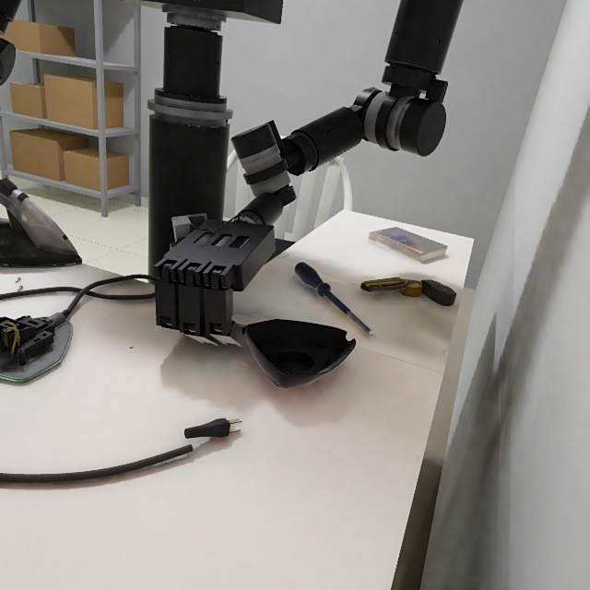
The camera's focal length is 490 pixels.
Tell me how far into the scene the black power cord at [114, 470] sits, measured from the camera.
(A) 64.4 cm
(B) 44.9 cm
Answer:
B
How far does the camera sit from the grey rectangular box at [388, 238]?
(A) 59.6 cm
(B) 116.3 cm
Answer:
B
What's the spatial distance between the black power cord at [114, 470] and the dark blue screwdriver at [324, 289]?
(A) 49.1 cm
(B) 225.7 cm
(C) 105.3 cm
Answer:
A
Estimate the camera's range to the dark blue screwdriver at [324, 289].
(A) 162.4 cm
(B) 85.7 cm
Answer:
B
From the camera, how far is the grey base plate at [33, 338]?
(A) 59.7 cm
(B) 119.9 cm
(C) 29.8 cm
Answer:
A
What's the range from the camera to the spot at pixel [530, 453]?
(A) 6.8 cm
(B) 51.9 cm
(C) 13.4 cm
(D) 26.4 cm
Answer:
B
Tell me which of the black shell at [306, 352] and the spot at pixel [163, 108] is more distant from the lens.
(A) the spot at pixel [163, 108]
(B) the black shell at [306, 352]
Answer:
A
